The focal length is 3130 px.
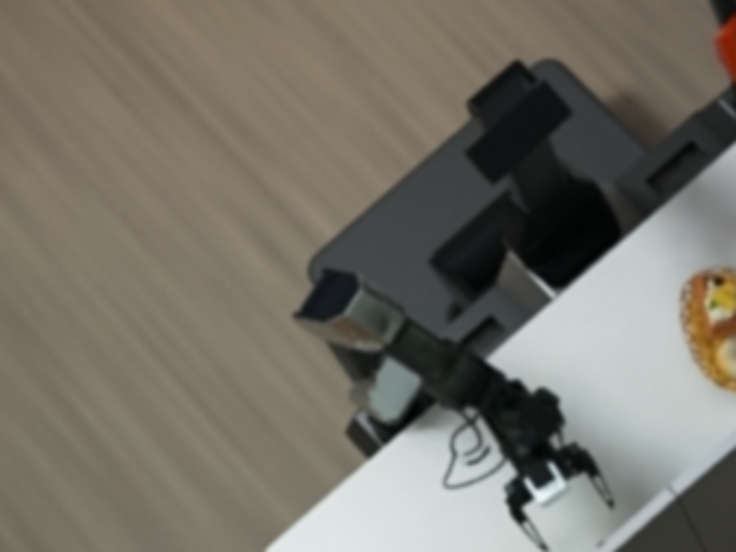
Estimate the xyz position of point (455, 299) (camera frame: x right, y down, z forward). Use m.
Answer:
(0.131, 0.036, 4.674)

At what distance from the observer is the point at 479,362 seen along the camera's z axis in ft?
12.556

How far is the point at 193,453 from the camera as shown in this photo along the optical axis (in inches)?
199.83

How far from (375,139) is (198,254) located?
13.83 inches

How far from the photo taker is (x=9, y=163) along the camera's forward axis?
5.378 meters

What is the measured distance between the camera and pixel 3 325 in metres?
5.257

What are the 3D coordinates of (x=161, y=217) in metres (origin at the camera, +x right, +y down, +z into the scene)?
(-0.346, -0.098, 5.262)

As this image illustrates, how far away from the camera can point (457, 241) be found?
180.59 inches

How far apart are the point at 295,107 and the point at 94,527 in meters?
0.789

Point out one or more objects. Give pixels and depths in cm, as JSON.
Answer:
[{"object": "brown toy dessert", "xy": [730, 299], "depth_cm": 403.6}]

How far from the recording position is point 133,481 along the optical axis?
5.084 metres

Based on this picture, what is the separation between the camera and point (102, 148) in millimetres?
5343

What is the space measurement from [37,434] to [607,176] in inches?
41.91

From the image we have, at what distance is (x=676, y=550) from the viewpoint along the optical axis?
11.013ft
